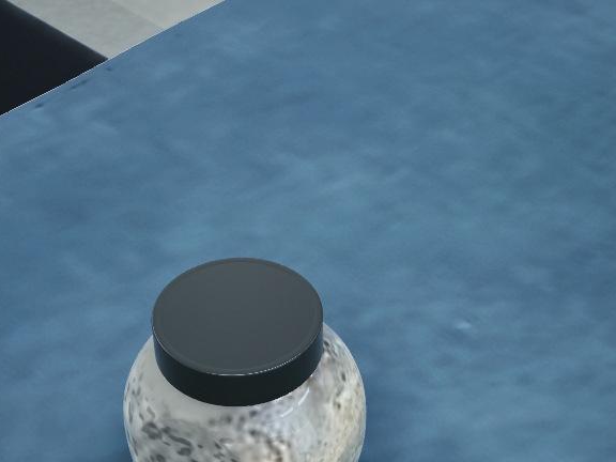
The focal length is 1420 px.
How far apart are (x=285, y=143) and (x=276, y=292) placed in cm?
24.6

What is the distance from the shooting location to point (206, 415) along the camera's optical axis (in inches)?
20.50

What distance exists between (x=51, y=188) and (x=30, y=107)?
0.078m

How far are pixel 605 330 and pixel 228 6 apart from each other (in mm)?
347

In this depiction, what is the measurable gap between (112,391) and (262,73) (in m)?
0.261

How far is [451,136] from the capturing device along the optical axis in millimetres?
778

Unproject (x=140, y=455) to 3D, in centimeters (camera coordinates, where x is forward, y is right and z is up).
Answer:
(55.3, -6.5, -8.8)

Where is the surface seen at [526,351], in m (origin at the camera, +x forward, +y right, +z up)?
(0.651, 0.100, -0.055)

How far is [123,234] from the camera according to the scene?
2.354 feet

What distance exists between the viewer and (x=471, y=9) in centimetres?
87.9

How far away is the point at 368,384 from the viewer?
636mm

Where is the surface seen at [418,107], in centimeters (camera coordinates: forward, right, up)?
(79.9, 6.2, 7.0)

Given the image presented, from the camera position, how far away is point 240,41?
0.854 meters

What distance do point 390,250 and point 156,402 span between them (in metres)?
0.207

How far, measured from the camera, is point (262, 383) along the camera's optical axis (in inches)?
20.13

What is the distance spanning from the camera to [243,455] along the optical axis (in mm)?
522

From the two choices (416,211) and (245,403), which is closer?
(245,403)

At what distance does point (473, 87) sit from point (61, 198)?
9.63 inches

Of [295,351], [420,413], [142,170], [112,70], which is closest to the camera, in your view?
[295,351]

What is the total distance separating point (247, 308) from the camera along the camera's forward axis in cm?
53.3

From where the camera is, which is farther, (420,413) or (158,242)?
(158,242)

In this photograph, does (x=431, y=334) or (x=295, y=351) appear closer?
(x=295, y=351)

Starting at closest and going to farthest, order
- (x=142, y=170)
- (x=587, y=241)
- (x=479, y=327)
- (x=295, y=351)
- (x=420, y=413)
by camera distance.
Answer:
(x=295, y=351)
(x=420, y=413)
(x=479, y=327)
(x=587, y=241)
(x=142, y=170)
